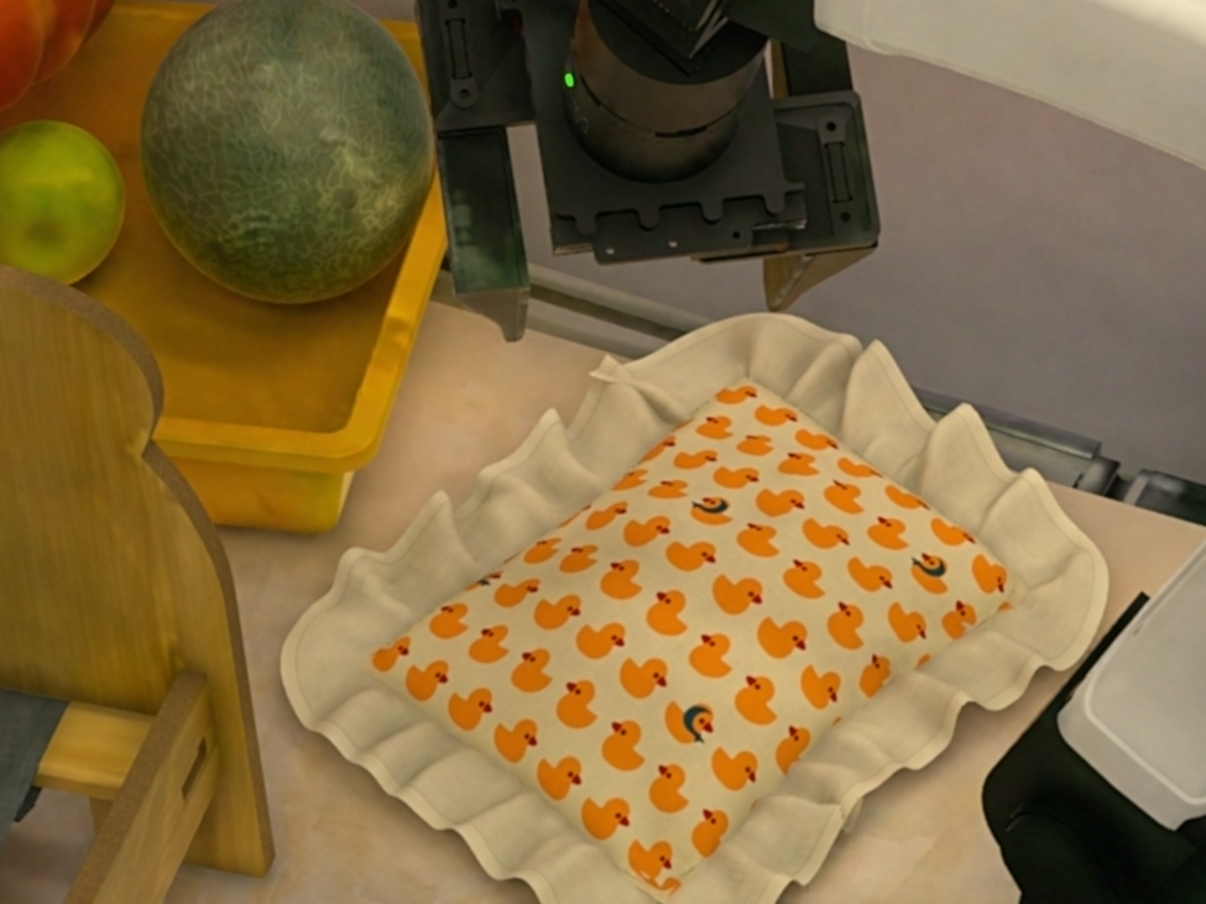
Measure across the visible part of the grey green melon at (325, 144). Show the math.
Physical span ≈ 11.3 cm
Edge pixels: (139, 144), (432, 144)
Apparent span = 432 - 139 = 293 px
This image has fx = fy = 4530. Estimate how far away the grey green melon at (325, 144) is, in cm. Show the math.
Depth = focal length * physical span / apparent span = 4530 * 11.3 / 293 = 174.7 cm
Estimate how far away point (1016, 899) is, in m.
1.562
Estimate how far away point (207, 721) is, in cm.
151.6
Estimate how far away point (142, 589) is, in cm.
148.7
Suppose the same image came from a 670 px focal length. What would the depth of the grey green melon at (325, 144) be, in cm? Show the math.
Depth = focal length * physical span / apparent span = 670 * 11.3 / 293 = 25.8 cm
